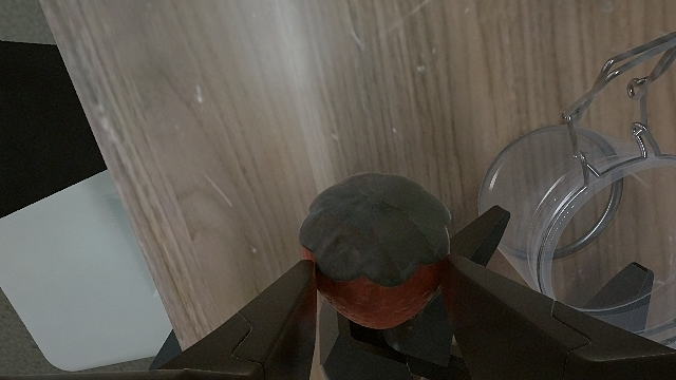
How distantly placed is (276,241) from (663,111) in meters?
0.22

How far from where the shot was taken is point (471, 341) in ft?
0.29

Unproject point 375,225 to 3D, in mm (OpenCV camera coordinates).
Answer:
(9, 9, 99)

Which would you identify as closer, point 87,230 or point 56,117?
point 56,117

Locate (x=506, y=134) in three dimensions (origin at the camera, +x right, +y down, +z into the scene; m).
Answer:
(0.091, -0.030, 0.210)

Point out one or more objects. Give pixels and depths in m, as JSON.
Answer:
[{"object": "red strawberry", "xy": [391, 273], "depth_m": 0.094}]

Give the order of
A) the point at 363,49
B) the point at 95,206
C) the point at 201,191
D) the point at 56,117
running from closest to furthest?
the point at 363,49, the point at 201,191, the point at 56,117, the point at 95,206

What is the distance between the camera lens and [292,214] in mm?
223

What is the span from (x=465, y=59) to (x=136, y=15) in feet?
0.54

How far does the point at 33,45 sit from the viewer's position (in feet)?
1.26

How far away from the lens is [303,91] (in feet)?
0.66

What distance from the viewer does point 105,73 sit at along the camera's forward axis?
0.648ft

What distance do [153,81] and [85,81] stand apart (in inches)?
1.37

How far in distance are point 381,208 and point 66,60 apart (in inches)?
7.42

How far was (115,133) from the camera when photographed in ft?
0.68

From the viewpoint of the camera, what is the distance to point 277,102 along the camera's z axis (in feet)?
0.67

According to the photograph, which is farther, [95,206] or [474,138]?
[95,206]

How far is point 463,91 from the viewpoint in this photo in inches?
8.00
